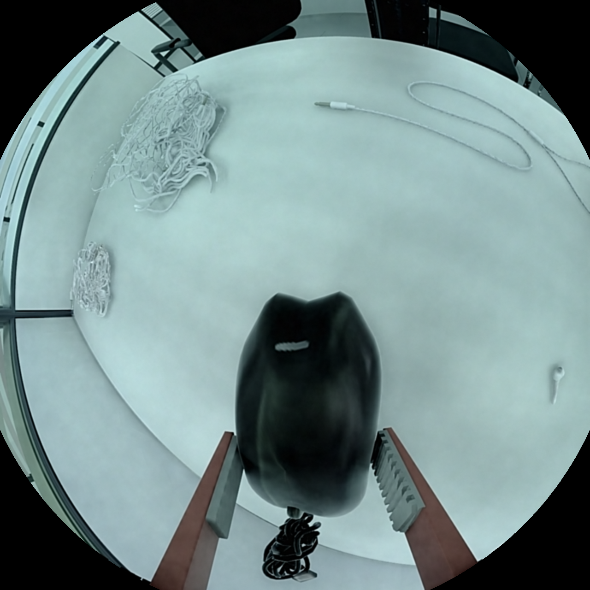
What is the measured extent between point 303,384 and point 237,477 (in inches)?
1.95

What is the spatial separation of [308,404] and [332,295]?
3.8 cm

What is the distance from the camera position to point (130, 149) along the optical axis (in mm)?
161

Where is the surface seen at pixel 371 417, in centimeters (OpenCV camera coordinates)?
(2.5, 4.0, 6.3)

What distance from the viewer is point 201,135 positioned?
0.158 m

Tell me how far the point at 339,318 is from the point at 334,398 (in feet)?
0.084

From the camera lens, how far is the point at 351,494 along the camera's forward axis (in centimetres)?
5.9

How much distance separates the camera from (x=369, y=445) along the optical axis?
2.47 inches

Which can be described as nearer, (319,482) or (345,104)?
(319,482)

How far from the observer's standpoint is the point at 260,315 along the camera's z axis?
0.084 meters

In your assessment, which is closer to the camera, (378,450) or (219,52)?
(378,450)

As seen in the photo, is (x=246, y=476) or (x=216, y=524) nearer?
(x=216, y=524)

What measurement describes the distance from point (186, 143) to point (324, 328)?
0.692 feet

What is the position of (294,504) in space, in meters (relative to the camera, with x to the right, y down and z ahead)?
(0.000, 0.087, 0.064)

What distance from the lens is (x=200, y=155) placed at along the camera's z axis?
16.1 centimetres

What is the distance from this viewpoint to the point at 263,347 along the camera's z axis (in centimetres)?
7.3

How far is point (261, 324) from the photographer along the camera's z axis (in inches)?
3.12

